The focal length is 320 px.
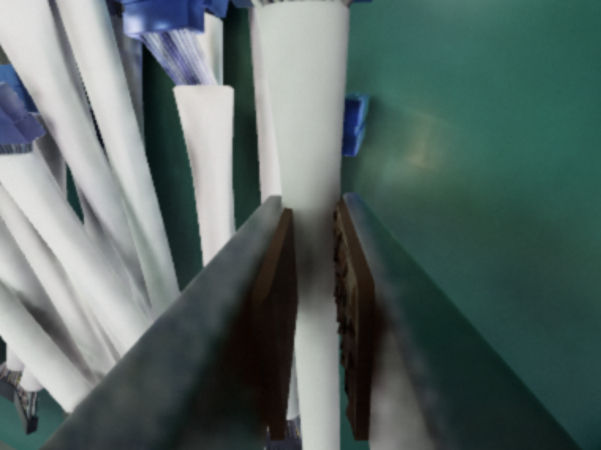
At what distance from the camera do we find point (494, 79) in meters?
0.099

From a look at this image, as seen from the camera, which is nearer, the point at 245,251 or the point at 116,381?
the point at 116,381

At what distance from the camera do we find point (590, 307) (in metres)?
0.107

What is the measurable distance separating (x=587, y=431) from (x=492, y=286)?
0.081 metres

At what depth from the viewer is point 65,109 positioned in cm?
12.0

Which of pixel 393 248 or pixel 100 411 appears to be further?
pixel 393 248

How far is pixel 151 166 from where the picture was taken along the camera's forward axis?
0.488 feet

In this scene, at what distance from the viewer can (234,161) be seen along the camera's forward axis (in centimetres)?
13.5

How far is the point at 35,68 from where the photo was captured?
0.377 feet

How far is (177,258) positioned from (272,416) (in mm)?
133

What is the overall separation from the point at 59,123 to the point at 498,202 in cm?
15.3

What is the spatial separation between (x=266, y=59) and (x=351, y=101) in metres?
0.028

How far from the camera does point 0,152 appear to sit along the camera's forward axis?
0.354 feet

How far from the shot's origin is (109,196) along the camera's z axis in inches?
5.18

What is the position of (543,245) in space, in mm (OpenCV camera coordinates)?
(85, 8, 107)

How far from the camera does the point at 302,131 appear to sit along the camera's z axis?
6.8 cm

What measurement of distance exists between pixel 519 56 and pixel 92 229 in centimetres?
16.9

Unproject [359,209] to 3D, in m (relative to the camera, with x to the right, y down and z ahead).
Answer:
(0.012, -0.002, 0.064)

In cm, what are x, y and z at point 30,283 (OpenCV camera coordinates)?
(-11.7, 2.8, 14.6)
